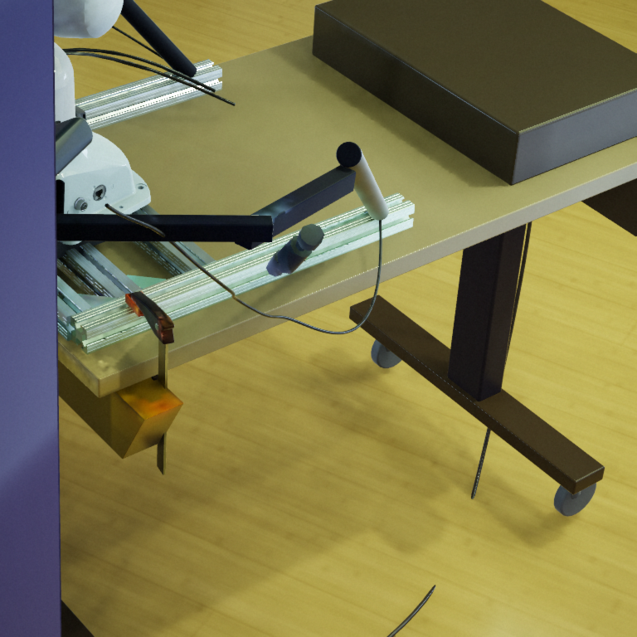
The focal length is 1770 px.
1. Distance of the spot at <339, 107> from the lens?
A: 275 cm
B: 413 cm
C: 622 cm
A
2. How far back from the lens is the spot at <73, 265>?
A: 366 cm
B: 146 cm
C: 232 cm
C
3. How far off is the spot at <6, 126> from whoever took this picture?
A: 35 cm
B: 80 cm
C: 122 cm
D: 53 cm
C
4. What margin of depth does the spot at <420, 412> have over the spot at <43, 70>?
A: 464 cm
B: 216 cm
B
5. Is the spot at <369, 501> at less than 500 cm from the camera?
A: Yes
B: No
A
